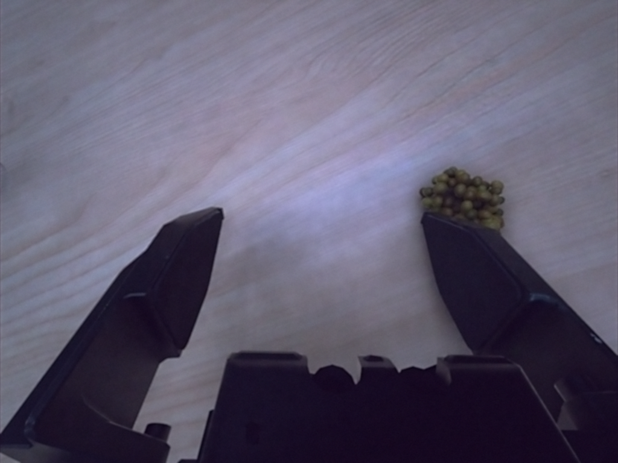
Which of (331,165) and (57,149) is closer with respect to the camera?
(331,165)

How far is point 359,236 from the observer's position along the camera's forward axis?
0.379 ft

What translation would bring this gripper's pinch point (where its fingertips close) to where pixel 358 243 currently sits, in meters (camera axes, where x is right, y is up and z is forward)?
(0.014, -0.013, 0.005)

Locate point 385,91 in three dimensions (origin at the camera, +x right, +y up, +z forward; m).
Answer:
(0.040, 0.073, 0.138)

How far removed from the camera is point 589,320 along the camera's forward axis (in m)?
0.091

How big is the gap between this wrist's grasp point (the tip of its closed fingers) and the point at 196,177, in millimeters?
80

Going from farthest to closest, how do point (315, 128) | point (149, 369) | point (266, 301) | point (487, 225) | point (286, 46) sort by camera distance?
point (286, 46) > point (315, 128) > point (266, 301) > point (487, 225) > point (149, 369)

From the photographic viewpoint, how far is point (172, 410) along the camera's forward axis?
0.107 m

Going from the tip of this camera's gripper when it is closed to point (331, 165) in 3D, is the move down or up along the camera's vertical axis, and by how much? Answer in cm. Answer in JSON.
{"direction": "up", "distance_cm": 2.6}

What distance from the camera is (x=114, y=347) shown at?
0.055 m

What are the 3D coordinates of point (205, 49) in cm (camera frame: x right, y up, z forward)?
(-7.0, 12.3, 17.8)

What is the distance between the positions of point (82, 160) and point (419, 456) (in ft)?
0.715

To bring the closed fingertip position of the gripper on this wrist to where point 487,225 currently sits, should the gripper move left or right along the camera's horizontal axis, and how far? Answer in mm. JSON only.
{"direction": "right", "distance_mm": 56}

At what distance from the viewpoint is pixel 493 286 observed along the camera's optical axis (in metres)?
0.069

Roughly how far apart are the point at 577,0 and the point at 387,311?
185 millimetres

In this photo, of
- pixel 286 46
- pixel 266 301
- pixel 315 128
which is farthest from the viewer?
pixel 286 46

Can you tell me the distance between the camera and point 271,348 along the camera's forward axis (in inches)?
4.23

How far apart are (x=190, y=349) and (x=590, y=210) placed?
0.171 m

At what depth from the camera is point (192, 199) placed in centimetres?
13.9

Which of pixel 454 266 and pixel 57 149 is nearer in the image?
pixel 454 266

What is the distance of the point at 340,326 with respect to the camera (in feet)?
0.345

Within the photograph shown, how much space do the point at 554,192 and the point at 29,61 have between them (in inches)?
14.44

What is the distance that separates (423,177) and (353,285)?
0.191 ft

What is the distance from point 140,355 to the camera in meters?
0.064

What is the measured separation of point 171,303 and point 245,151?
9.9cm

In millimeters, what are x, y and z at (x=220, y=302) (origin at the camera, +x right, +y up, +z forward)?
(-40, -32, 118)

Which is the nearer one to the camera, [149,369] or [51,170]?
[149,369]
